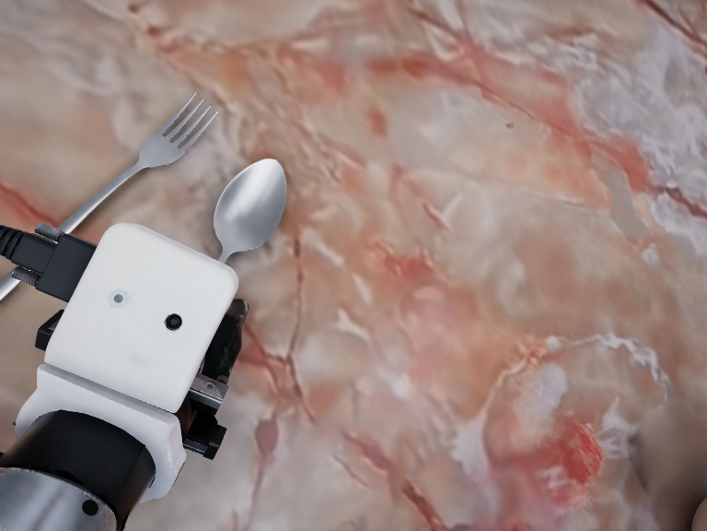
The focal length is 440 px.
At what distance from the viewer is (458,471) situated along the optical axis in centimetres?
30.6

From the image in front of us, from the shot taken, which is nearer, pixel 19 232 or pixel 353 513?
pixel 19 232

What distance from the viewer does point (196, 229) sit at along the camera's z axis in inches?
11.71

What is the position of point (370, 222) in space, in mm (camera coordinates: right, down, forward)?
(13, -33, 335)

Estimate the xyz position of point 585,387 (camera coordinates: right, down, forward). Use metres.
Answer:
(0.186, 0.098, 0.352)

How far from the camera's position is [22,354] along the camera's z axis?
0.831 ft

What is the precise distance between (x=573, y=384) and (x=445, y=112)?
25.0 cm

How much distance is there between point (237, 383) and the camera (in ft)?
0.921

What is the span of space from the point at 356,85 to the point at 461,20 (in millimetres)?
139

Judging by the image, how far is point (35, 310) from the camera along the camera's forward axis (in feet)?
0.854

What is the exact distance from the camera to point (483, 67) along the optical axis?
1.335 ft

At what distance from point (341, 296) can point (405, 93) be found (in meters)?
0.187

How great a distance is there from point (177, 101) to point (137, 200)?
0.080 meters

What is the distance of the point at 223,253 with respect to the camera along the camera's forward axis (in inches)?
11.32

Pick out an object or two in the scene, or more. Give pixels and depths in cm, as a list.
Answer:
- silver fork (151,156): 29.6 cm
- silver spoon (256,199): 30.8 cm

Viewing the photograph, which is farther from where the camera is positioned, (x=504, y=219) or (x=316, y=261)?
(x=504, y=219)

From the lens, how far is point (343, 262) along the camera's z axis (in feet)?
1.052

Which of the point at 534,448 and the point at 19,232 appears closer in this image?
the point at 19,232
